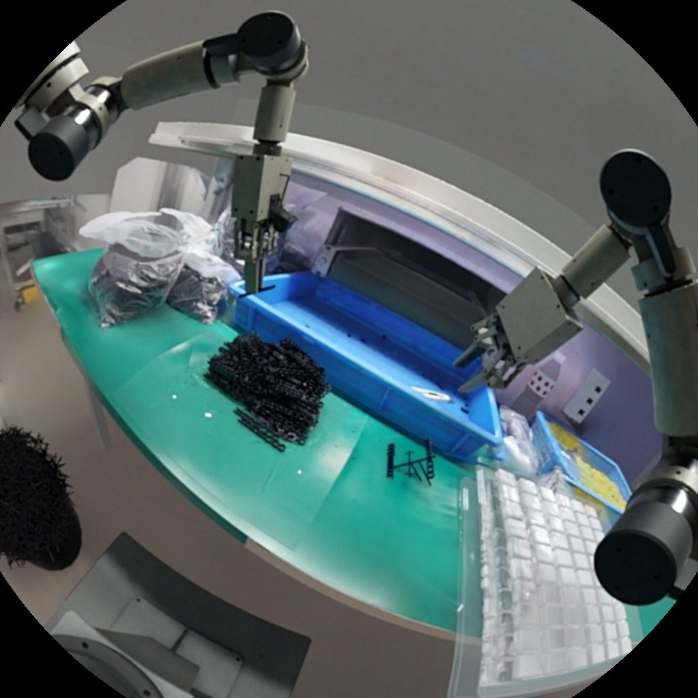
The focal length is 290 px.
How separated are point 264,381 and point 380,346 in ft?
1.226

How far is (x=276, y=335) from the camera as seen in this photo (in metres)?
0.495

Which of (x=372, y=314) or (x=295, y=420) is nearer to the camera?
(x=295, y=420)

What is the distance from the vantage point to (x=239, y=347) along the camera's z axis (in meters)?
0.405

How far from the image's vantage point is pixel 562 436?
514 mm

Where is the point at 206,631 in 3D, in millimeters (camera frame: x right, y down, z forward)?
(-293, 579, 322)

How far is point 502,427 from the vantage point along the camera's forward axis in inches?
21.59

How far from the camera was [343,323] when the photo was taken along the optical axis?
71.7 cm

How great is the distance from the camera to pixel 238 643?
328 mm

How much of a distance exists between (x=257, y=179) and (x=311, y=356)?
0.968ft

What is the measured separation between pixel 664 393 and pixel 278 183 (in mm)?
464

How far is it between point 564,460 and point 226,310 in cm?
75.0

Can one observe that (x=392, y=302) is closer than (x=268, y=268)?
No

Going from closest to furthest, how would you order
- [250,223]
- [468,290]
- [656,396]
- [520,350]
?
1. [656,396]
2. [520,350]
3. [250,223]
4. [468,290]

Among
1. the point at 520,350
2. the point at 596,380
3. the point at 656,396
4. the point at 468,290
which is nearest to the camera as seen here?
the point at 656,396

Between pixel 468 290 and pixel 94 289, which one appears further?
pixel 468 290

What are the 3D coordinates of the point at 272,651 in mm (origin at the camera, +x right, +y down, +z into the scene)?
(-159, 633, 338)

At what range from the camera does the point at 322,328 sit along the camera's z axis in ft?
2.110

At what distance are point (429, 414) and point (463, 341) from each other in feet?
0.932

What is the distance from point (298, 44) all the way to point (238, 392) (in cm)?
40.5

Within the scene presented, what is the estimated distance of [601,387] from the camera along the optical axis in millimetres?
556

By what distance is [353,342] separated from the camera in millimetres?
643

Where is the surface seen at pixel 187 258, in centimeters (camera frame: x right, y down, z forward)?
(-29.4, -16.5, 44.3)
